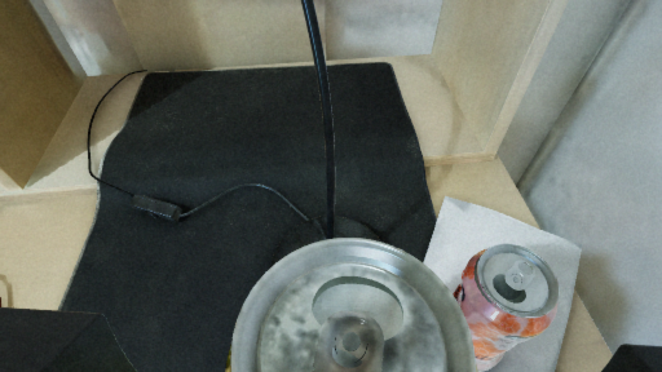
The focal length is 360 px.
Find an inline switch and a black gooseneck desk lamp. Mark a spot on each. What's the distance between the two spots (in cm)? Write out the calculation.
Inline switch: pixel (166, 211), depth: about 41.2 cm
Black gooseneck desk lamp: pixel (323, 224), depth: about 40.1 cm
Offset across the image: about 18.0 cm
Depth offset = 41.2 - 40.1 = 1.1 cm
Distance = sqrt(offset across the image^2 + depth offset^2) = sqrt(18.0^2 + 1.1^2) = 18.0 cm
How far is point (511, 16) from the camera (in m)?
0.39
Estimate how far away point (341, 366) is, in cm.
8.1
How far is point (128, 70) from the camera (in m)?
0.64
